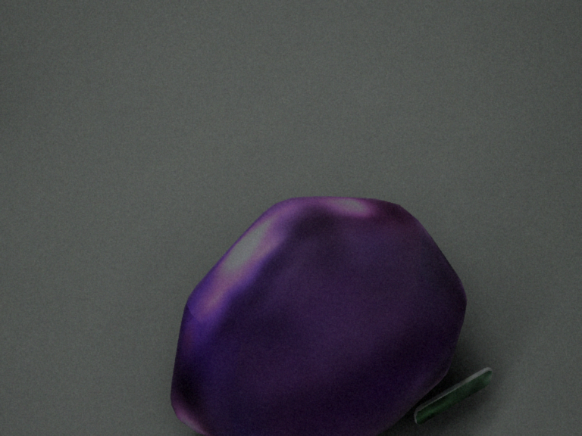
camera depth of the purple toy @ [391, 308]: 41.2cm.
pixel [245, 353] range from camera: 40.6cm.
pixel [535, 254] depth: 48.3cm.
